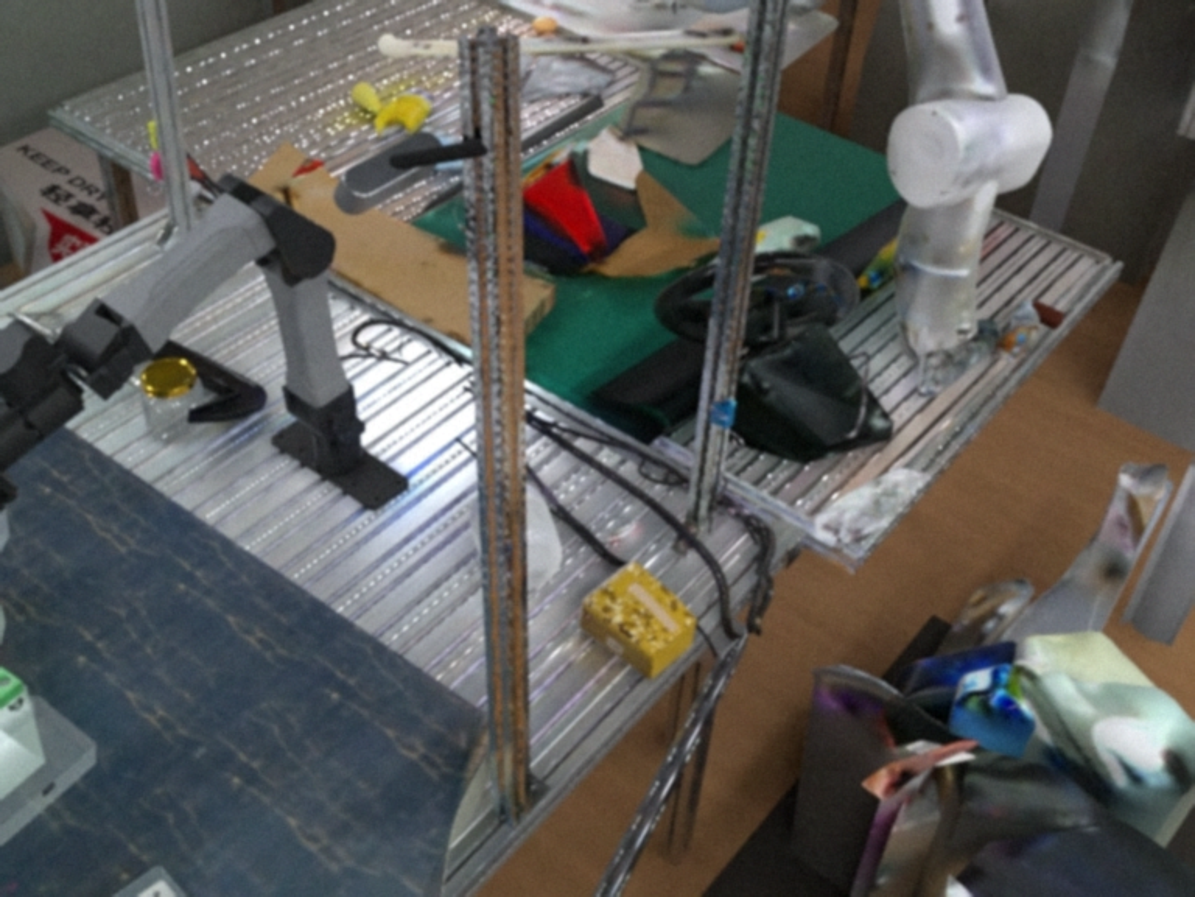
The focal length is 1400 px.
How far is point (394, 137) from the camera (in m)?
2.59
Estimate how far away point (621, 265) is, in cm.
229.2
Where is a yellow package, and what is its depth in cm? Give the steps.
Pixel: (632, 598)
Edges: (600, 584), (675, 659)
Size in the image = √((675 - 600)² + (659 - 584)²) = 106 px
Actual size ≈ 12.3 cm
Depth = focal length × actual size / size in the image = 1400 × 12.3 / 106 = 162.5 cm
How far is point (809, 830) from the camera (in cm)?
224.1
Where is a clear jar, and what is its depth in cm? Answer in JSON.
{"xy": [173, 410], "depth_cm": 183.8}
